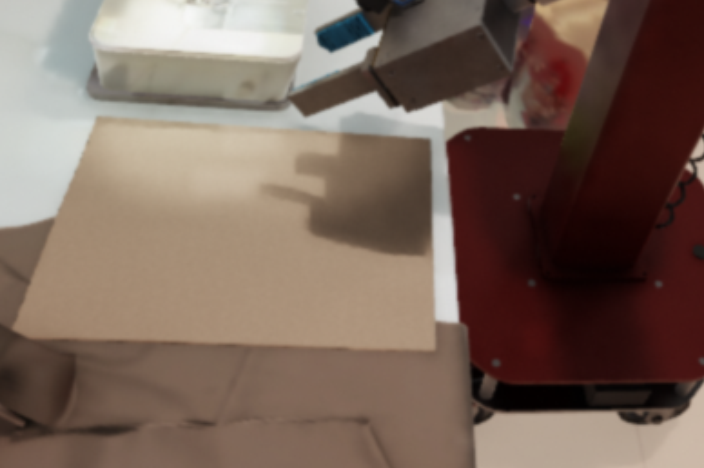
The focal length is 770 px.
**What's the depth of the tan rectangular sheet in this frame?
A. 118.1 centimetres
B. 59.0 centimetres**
B

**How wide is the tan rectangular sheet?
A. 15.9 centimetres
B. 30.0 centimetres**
B

